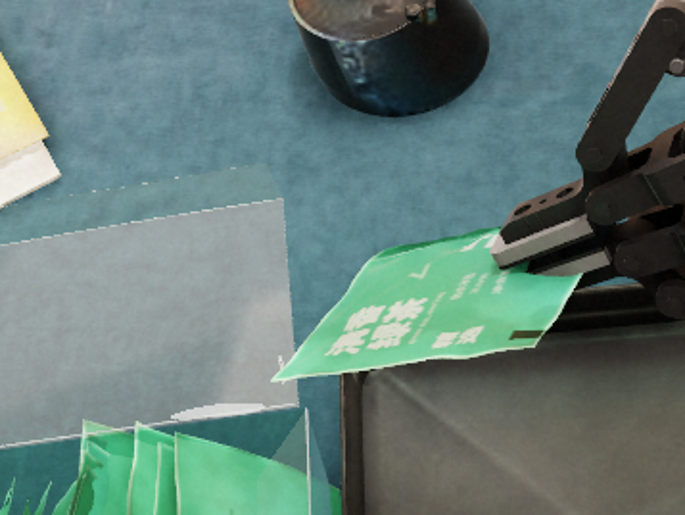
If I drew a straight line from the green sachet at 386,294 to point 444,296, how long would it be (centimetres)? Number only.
2.5

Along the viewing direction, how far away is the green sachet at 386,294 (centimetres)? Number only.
46.5

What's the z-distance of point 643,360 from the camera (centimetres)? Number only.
59.7

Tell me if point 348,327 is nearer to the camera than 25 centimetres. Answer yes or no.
No

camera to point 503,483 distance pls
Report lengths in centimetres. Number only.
57.8

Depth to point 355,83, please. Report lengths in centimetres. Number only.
69.2

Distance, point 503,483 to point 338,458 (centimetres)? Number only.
7.5

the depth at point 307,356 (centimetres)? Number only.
45.7

